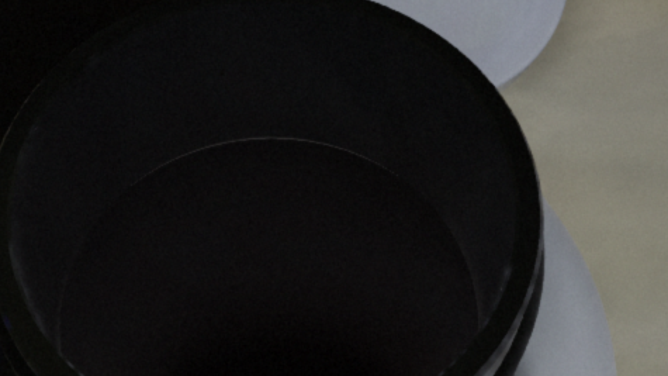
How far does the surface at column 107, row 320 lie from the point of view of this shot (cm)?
Around 13 centimeters.
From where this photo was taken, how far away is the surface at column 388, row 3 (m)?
Its depth is about 0.17 meters.
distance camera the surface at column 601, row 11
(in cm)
Roughly 18 centimeters from the viewpoint.
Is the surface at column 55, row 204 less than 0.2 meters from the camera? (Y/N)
Y
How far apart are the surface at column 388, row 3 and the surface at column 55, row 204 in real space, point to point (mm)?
Estimated: 95 millimeters.
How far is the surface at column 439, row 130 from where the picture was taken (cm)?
I'd estimate 8 centimeters.
